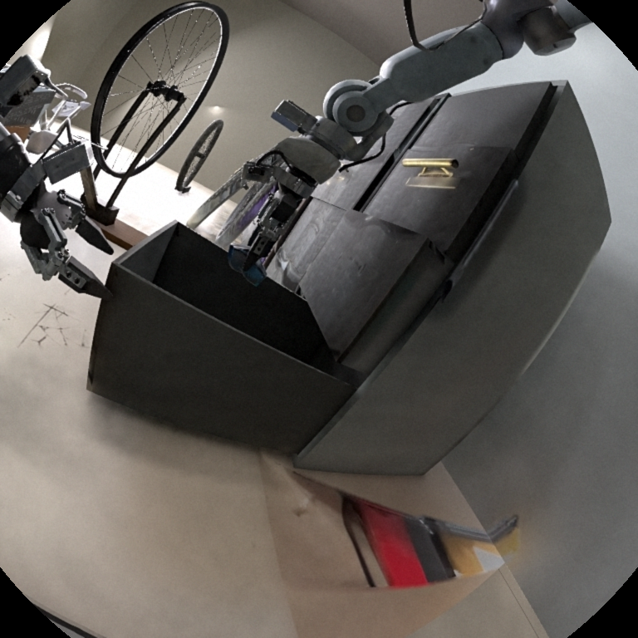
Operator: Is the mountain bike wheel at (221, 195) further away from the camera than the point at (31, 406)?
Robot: yes
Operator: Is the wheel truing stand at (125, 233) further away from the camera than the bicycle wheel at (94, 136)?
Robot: yes
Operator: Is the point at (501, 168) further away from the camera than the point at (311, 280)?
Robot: no
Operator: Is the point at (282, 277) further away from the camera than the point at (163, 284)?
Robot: yes
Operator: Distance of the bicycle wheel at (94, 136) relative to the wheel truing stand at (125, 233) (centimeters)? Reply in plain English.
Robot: Between the wheel truing stand at (125, 233) and the bicycle wheel at (94, 136), the distance is 32.0cm.
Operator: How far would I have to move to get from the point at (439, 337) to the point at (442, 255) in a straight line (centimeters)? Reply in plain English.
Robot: Between the point at (439, 337) and the point at (442, 255), the distance is 11.0cm.
